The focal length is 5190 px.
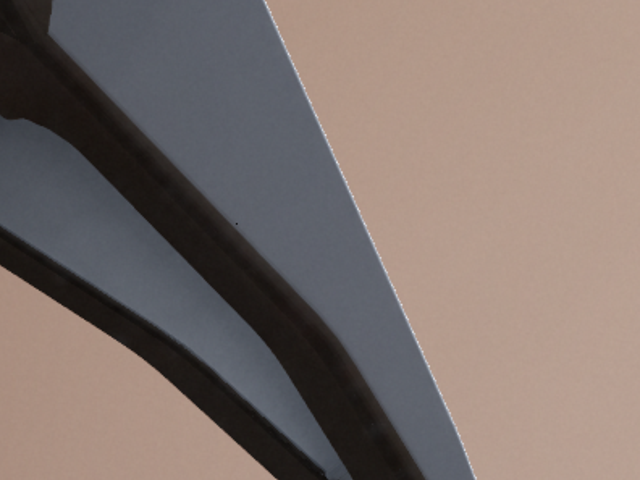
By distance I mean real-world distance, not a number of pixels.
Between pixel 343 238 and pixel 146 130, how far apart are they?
23mm

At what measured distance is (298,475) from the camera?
44.8 cm

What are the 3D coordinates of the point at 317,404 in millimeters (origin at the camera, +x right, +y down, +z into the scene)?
(0, 14, 432)

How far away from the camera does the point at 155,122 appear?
40.6 centimetres

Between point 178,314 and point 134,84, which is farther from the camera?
point 178,314

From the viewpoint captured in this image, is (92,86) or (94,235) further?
(94,235)

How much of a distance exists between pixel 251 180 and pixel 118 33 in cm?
1.9

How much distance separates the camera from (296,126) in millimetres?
414

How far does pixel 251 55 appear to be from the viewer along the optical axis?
1.343 ft

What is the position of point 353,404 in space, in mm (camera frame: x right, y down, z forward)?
(3, 14, 427)

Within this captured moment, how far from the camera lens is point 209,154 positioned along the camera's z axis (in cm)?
40.9

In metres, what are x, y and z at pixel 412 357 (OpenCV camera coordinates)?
(0.008, 0.010, 0.428)

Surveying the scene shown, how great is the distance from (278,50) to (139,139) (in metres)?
0.014

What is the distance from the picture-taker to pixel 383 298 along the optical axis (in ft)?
1.391

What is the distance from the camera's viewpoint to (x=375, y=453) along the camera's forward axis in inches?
16.98

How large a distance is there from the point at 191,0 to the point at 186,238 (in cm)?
2.3

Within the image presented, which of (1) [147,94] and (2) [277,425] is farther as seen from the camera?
(2) [277,425]

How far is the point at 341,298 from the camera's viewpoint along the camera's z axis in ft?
1.382

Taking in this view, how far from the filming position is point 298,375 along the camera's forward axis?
0.430 metres

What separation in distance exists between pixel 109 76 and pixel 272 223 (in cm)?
2.1
